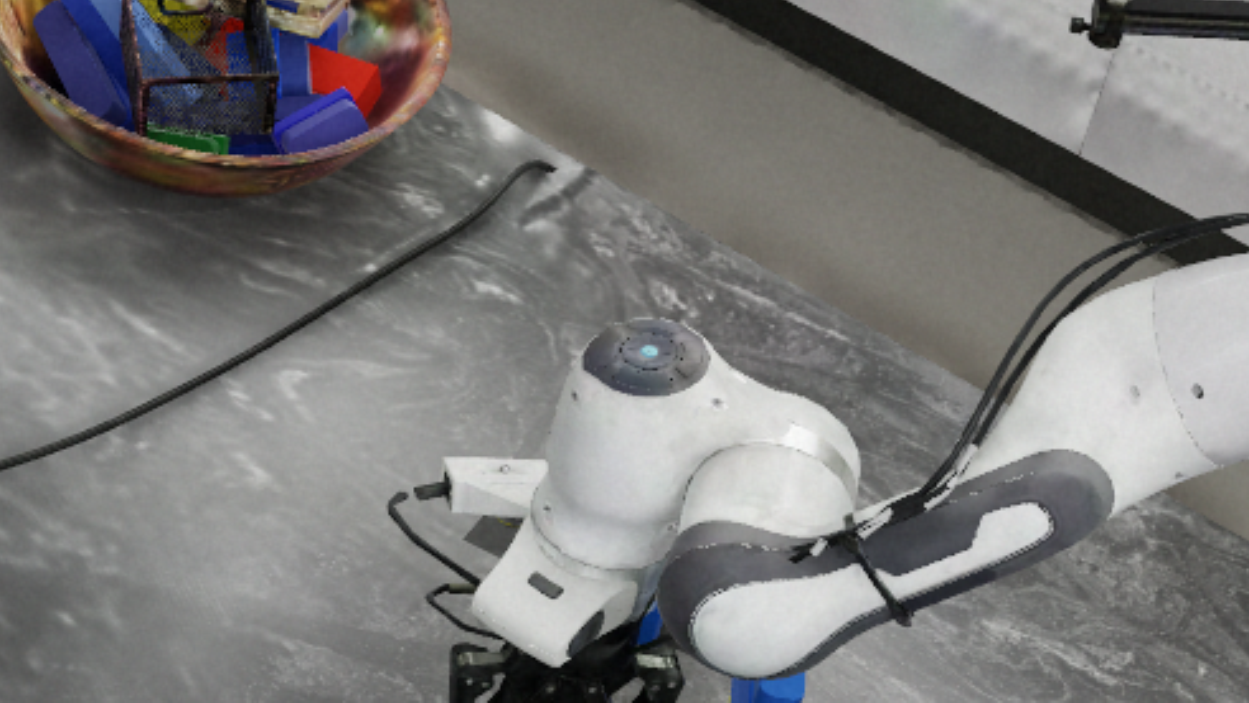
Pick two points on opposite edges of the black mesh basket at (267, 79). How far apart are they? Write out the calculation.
Physical size ≈ 11.1 cm
Edges: (121, 57), (274, 51)
Apparent size = √((274 - 121)² + (57 - 51)²) = 153 px
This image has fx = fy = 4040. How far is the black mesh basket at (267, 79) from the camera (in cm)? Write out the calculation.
Distance from the camera = focal length × physical size / apparent size = 4040 × 11.1 / 153 = 293.1 cm
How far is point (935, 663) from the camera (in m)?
2.672
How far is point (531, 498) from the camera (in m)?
2.421
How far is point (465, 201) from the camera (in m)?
2.970
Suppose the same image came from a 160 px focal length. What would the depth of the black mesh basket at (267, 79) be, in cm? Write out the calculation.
Distance from the camera = focal length × physical size / apparent size = 160 × 11.1 / 153 = 11.6 cm
